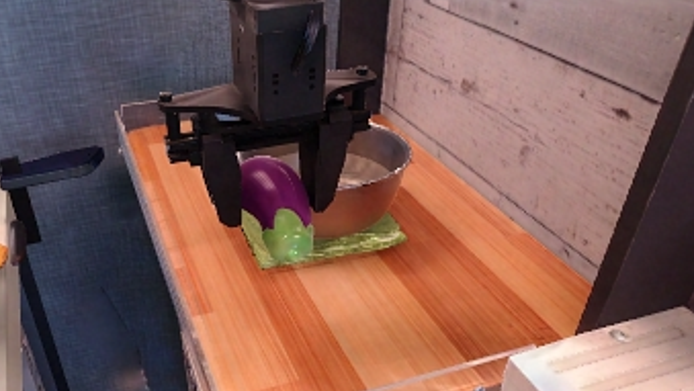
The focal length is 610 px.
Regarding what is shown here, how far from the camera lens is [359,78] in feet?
0.962

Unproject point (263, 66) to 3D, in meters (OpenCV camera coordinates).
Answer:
(-0.033, -0.050, 0.239)

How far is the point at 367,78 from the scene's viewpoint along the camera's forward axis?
0.963 feet

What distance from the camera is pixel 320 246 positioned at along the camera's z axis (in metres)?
0.415

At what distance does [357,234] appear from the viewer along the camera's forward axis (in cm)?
42.2

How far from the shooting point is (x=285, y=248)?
273 mm

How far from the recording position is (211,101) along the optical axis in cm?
26.5

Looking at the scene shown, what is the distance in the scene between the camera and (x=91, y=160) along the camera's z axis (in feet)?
1.695

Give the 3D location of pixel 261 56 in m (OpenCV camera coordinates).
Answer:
(-0.034, -0.053, 0.237)

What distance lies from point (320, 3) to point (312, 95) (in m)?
0.035

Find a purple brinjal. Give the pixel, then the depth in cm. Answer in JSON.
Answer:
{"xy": [293, 226], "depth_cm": 28.0}

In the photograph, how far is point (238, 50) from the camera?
264 millimetres
